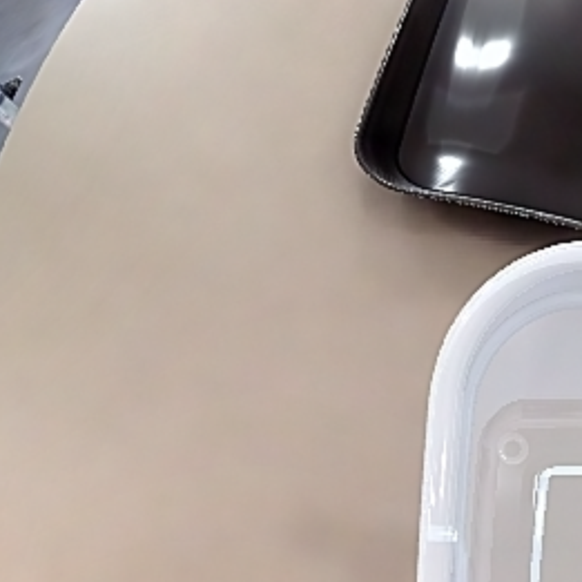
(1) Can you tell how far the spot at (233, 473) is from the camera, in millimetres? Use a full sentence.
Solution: Along the camera's viewing axis, the spot at (233, 473) is 202 millimetres out.
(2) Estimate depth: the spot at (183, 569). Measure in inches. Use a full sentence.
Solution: The distance between the lens and the spot at (183, 569) is 7.6 inches.
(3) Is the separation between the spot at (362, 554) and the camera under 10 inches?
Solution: Yes.
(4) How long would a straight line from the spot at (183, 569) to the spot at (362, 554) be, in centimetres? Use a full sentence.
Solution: The distance of the spot at (183, 569) from the spot at (362, 554) is about 8.1 centimetres.
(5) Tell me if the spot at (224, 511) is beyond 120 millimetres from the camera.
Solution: Yes.
